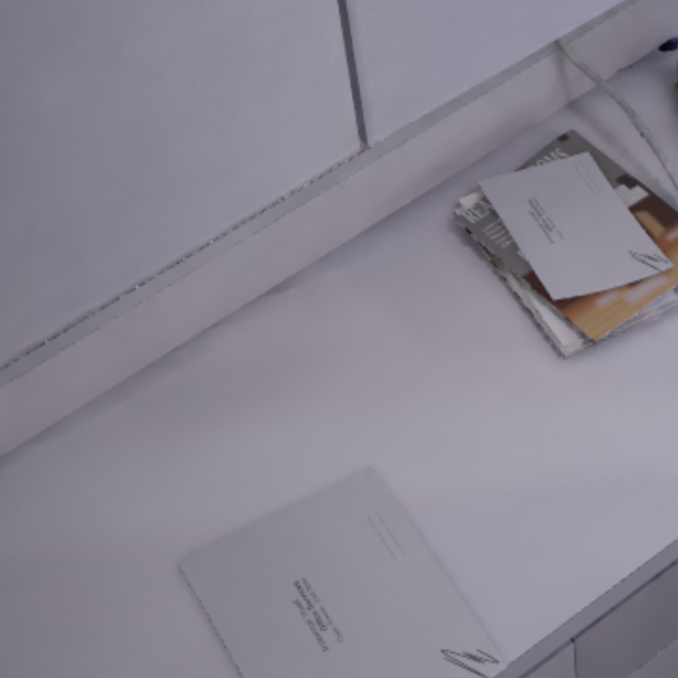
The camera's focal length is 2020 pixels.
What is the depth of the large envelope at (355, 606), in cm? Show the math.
Physical size ~ 23.6 cm
Edges: (241, 673), (436, 561)
Size in the image = sqrt((436 - 241)**2 + (673 - 561)**2) = 225 px
Depth = focal length * physical size / size in the image = 2020 * 23.6 / 225 = 211.9 cm
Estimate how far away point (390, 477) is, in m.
2.226
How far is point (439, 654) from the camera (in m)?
2.075
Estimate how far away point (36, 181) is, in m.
1.637
